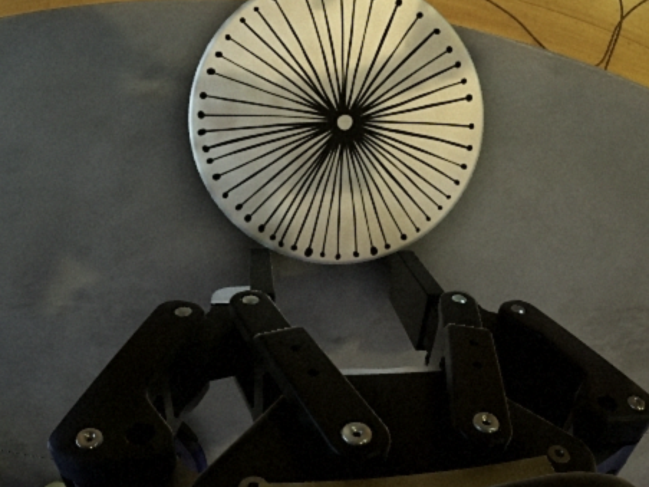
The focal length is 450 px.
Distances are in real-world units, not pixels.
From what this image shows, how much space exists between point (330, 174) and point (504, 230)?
80 millimetres

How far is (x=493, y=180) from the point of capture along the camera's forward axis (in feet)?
0.558

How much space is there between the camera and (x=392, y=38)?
0.138m

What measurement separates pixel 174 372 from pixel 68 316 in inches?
3.40

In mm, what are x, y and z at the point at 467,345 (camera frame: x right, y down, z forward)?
(34, 23, 99)

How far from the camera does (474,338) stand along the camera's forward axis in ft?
0.336

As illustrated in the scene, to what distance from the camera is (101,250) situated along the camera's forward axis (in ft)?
0.519

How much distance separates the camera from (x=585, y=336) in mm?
210

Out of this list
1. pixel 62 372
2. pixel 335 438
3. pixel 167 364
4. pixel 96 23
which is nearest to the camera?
pixel 335 438

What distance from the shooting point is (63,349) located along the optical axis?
171 mm

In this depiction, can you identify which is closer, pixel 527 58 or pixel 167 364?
pixel 167 364

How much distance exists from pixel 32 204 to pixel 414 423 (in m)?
0.155

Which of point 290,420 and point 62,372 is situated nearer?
point 290,420

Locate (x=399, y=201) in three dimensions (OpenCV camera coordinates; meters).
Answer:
(0.027, -0.015, 0.159)

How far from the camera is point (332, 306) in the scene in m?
0.181

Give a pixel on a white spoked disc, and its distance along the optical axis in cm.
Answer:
(333, 84), 14.1 cm

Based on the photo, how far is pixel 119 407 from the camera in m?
0.076

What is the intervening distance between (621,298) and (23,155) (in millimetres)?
287
